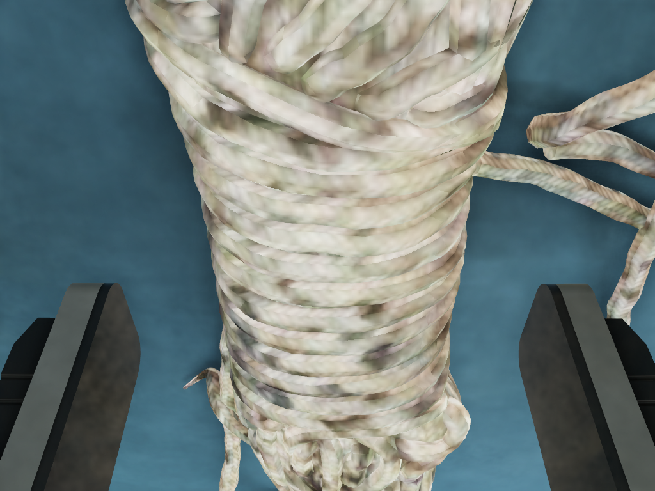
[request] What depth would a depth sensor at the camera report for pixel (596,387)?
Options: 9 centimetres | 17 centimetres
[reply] 9 centimetres
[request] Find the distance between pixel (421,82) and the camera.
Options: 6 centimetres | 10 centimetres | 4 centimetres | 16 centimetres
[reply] 6 centimetres
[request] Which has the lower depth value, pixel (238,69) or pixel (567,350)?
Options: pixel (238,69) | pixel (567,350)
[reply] pixel (238,69)
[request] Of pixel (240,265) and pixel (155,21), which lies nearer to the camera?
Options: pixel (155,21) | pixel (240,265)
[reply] pixel (155,21)
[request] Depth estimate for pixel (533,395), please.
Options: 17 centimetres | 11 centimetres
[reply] 11 centimetres
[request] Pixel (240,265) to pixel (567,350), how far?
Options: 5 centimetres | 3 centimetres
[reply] 5 centimetres
